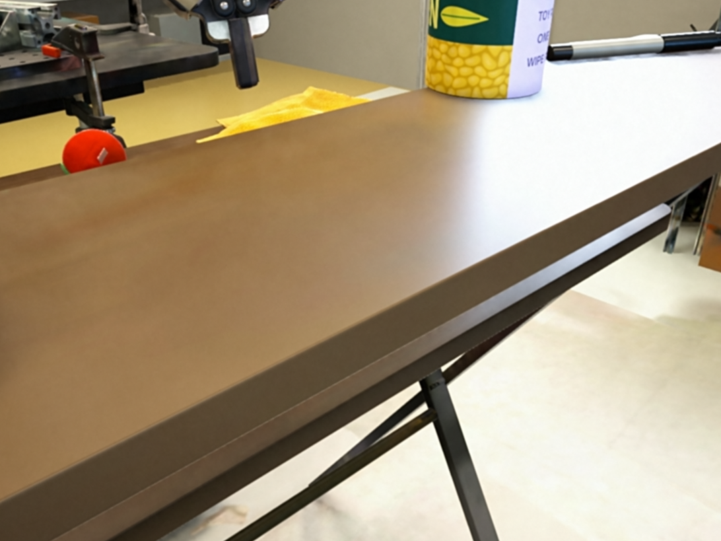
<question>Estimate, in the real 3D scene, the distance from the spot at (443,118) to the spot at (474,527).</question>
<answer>The straight-line distance between the spot at (443,118) and the spot at (474,527) is 0.666 meters.</answer>
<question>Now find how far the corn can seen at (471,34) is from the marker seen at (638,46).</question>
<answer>A straight line from the marker seen at (638,46) to the corn can seen at (471,34) would be 0.165 meters long.</answer>
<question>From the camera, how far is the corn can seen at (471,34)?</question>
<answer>Along the camera's viewing axis, the corn can seen at (471,34) is 0.345 meters out.</answer>
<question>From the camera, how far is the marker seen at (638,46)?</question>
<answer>The range from the camera to the marker seen at (638,46) is 0.450 meters.</answer>
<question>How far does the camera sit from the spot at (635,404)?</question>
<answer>The camera sees the spot at (635,404) at a depth of 1.436 meters.</answer>
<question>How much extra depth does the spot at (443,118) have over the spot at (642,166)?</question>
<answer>From the viewpoint, the spot at (443,118) is farther than the spot at (642,166) by approximately 0.053 meters.</answer>
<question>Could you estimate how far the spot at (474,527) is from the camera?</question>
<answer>The spot at (474,527) sits 0.859 meters from the camera.</answer>
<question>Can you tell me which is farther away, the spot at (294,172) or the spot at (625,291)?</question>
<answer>Out of the spot at (294,172) and the spot at (625,291), the one further from the camera is the spot at (625,291).</answer>
